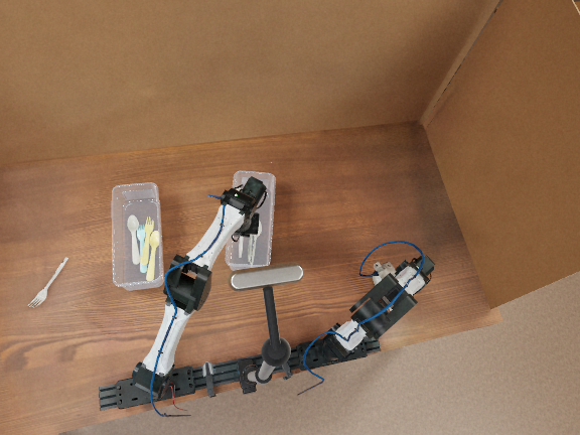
depth order the point at (62,5) vs the clear plastic container at (130,204) - farther ... the clear plastic container at (130,204)
Distance (the point at (144,244), the clear plastic container at (130,204)) ... 0.15 m
real distance the point at (322,22) to the point at (62,5) ... 0.60 m
camera range to the point at (164,132) ... 1.55 m
camera range gap the point at (144,244) over the point at (425,16) ... 0.21 m
the point at (203,138) z distance from camera ... 1.62 m
3D distance between the point at (203,138) and the point at (425,16) ... 0.80 m
